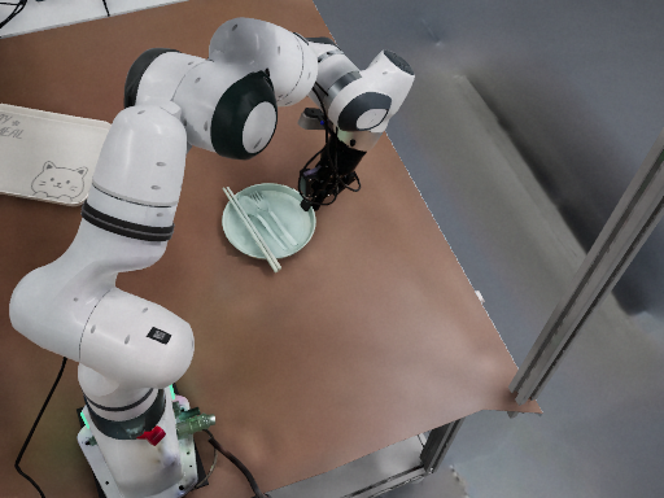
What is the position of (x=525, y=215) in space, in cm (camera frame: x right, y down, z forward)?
(61.7, -10.5, 261.5)

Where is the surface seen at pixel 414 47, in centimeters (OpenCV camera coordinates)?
(30.2, -73.9, 301.1)

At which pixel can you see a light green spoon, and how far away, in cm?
(250, 209), 164.1 cm

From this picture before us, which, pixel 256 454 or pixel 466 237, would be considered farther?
pixel 466 237

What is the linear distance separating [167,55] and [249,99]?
0.148m

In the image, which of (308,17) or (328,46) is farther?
(308,17)

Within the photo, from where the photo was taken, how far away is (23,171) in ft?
5.444

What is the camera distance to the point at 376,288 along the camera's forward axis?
1.570 meters

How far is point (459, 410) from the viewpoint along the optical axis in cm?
144.3

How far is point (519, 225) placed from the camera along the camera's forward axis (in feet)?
8.507

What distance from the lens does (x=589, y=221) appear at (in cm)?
262.1

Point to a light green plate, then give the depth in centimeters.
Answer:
(282,200), 166.5 centimeters

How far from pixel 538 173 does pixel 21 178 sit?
66.62 inches

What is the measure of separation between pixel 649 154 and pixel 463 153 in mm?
1818

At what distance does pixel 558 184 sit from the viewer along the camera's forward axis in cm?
269.6

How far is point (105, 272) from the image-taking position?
41.12 inches

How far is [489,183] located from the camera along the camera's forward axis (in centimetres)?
267.8

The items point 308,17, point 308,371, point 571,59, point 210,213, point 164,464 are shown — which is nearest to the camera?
point 164,464

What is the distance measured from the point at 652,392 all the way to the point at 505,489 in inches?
21.08
